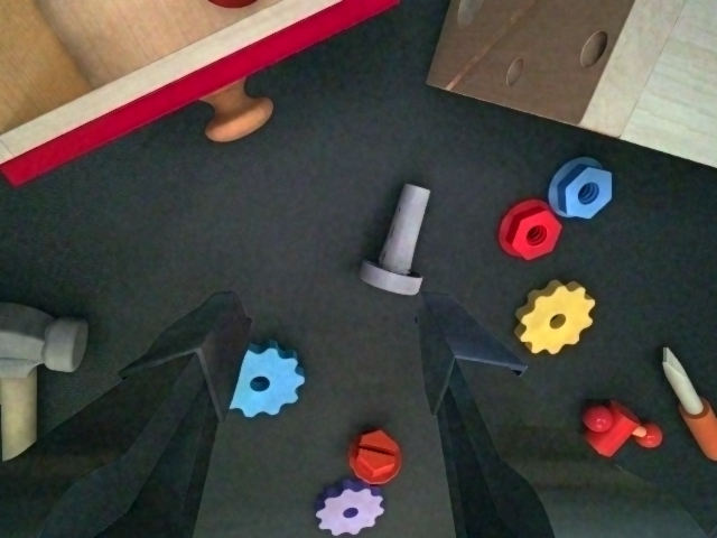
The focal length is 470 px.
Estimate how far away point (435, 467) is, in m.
0.36
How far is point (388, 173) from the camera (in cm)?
24.7
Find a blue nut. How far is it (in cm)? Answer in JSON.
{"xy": [594, 181], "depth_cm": 25.8}
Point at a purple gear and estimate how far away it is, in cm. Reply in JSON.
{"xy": [364, 500], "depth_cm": 34.5}
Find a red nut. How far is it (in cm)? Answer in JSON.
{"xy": [541, 239], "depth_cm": 27.1}
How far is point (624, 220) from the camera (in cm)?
29.0
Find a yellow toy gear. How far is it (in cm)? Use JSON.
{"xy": [561, 297], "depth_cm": 29.6}
